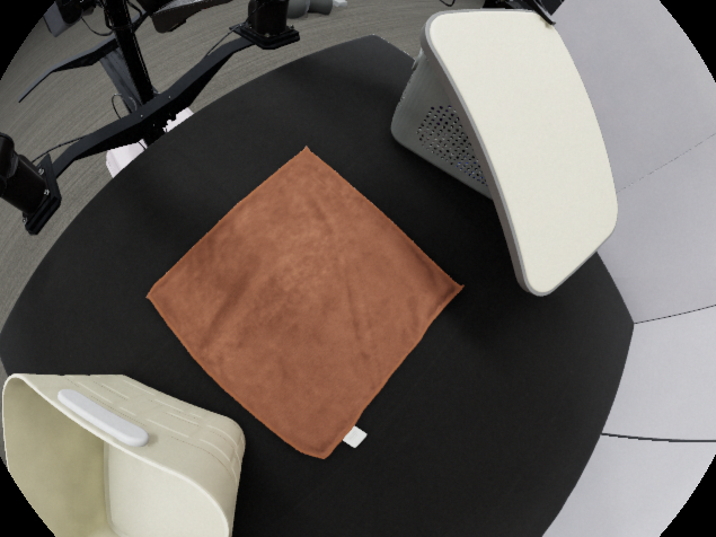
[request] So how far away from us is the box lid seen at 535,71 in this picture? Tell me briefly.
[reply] Somewhere near 22.1cm.
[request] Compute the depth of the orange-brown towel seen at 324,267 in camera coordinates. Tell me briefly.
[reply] Roughly 38.7cm from the viewpoint.
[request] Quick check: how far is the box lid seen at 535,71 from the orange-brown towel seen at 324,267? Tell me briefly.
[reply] I'd say 38.1cm.
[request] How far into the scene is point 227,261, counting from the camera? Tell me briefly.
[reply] It's about 35.5cm away.
